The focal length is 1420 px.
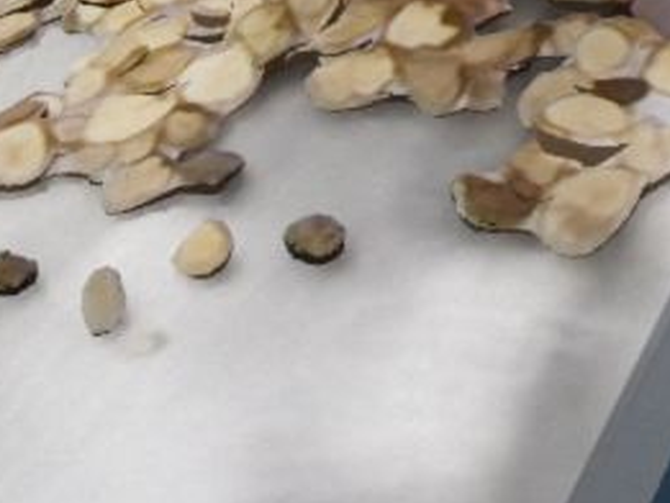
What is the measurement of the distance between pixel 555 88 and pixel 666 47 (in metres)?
0.02

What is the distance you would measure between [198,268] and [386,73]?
0.06 metres

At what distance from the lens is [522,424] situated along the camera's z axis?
0.641 ft

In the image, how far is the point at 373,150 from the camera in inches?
9.93

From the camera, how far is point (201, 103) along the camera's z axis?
0.891 feet

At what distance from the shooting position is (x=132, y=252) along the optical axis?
24.8 cm

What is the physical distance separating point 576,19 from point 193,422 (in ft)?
0.35

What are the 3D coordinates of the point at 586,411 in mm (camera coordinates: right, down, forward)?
(34, 22, 194)

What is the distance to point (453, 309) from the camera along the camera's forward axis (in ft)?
0.71

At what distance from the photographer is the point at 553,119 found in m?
0.23

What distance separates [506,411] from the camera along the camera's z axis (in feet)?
0.65

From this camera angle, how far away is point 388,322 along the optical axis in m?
0.22

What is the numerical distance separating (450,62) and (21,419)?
0.10 meters

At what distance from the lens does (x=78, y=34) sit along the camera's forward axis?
0.31 m

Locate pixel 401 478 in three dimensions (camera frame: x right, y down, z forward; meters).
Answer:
(0.009, 0.031, 0.194)

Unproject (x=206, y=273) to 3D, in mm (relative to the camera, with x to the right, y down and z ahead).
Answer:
(-21, 4, 235)
